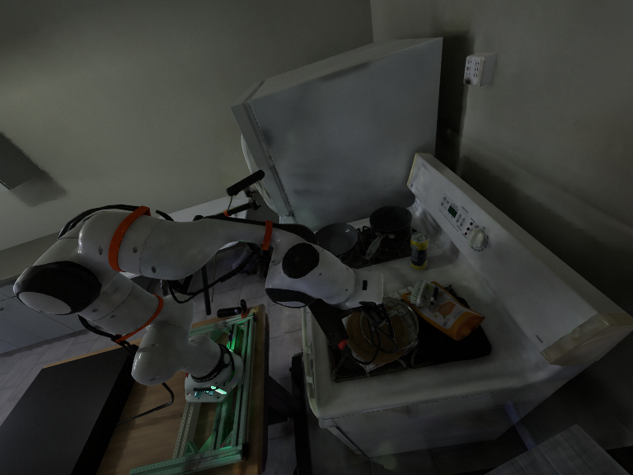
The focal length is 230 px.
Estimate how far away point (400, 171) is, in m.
1.032
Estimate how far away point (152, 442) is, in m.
0.828
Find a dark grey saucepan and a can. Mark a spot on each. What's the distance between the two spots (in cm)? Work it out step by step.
Dark grey saucepan: pixel (390, 223), depth ≈ 102.7 cm
Can: pixel (422, 237), depth ≈ 77.9 cm
Gap across the image ≈ 7.2 cm
Depth gap = 102.7 - 77.9 = 24.8 cm
Total distance = sqrt(gap across the image^2 + depth gap^2) = sqrt(7.2^2 + 24.8^2) = 25.8 cm
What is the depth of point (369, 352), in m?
0.643
